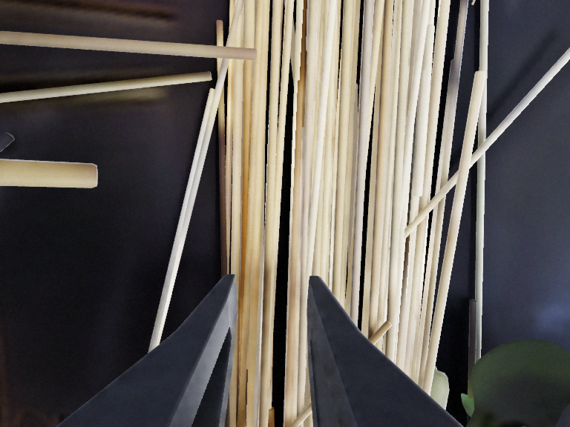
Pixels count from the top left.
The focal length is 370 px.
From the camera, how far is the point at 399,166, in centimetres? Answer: About 11.6 centimetres from the camera.
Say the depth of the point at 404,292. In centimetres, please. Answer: It's about 12.9 centimetres away.
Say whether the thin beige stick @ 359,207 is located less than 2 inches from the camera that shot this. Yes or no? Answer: No.
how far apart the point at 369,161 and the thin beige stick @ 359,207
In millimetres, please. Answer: Just about 18 millimetres.
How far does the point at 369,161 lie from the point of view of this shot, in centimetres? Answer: About 12.6 centimetres from the camera.
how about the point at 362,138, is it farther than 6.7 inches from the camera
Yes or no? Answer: No.
